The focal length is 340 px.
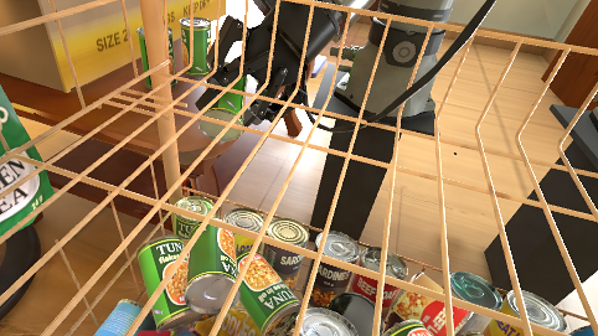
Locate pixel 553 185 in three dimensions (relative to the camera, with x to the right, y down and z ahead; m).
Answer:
(0.539, 0.038, 0.796)

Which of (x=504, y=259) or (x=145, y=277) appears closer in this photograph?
(x=145, y=277)

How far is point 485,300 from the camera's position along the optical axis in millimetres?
384

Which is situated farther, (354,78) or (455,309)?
(354,78)

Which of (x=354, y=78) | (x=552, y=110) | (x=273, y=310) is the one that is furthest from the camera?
(x=552, y=110)

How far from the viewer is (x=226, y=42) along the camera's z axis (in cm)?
35.5

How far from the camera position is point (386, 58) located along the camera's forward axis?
0.584 m

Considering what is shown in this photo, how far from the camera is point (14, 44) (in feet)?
1.551

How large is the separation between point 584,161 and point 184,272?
2.562 feet

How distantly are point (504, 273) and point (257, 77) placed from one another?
81.5 cm

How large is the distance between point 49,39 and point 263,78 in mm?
327

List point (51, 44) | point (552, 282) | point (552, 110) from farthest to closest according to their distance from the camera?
point (552, 282), point (552, 110), point (51, 44)

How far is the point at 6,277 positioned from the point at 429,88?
94.8 cm

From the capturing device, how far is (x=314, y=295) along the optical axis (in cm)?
42.0

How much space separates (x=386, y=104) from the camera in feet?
2.025

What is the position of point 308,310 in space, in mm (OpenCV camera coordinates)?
(7, 128, 303)

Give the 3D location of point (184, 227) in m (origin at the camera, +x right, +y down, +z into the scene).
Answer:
(-0.142, 0.073, 0.400)

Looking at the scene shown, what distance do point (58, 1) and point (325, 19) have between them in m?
0.374

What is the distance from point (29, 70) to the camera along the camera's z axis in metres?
0.493

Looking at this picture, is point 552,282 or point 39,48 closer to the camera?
point 39,48

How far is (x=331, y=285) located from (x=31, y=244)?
765mm

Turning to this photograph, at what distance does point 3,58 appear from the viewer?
1.630 feet

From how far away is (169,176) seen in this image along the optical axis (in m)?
0.414
